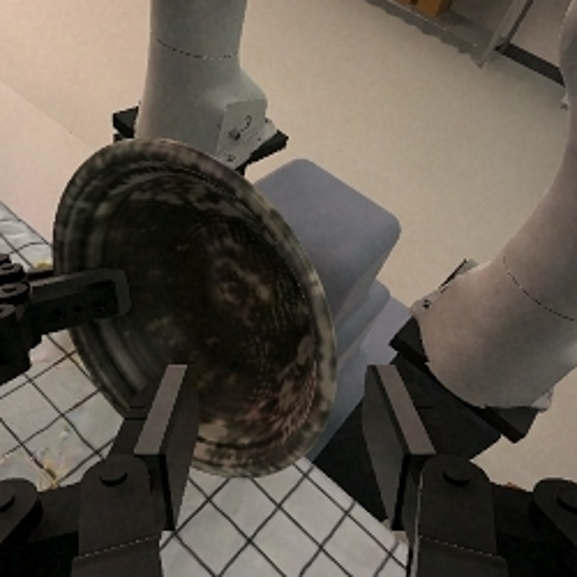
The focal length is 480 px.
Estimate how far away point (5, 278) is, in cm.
20.2
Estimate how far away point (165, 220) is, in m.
0.206
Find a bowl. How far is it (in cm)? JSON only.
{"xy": [192, 257], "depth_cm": 21.5}
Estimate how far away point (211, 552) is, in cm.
38.0
